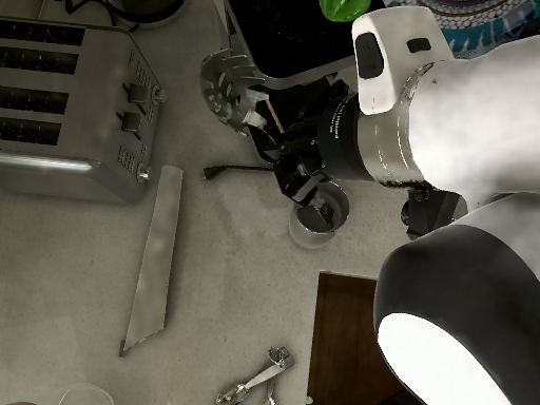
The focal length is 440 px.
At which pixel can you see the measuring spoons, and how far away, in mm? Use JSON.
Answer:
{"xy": [225, 397], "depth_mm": 722}

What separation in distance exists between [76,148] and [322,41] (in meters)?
0.37

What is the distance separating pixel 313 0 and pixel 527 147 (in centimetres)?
37.2

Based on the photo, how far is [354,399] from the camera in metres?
1.57

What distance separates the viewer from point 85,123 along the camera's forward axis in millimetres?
635

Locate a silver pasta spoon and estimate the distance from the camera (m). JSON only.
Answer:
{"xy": [218, 66], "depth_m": 0.405}

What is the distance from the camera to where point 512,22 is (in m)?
0.82

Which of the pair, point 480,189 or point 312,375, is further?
point 312,375

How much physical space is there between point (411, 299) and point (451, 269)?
0.91 inches

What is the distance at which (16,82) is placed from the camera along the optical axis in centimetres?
65.1

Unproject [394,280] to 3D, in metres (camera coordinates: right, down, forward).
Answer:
(0.063, 0.039, 0.222)

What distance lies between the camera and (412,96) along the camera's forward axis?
0.899 feet

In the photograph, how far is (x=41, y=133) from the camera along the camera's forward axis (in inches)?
27.00

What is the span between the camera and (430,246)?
214 millimetres

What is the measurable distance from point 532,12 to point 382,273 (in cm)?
80.6

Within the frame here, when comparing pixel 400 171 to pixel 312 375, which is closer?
pixel 400 171

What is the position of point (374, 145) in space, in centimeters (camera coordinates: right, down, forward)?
(7.1, -3.9, 29.9)

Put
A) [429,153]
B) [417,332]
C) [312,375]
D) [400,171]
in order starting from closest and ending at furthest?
1. [417,332]
2. [429,153]
3. [400,171]
4. [312,375]

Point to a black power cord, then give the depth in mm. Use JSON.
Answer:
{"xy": [210, 175], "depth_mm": 804}

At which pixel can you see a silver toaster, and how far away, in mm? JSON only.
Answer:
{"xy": [103, 130], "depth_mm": 637}

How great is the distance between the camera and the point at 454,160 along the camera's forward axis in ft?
0.86
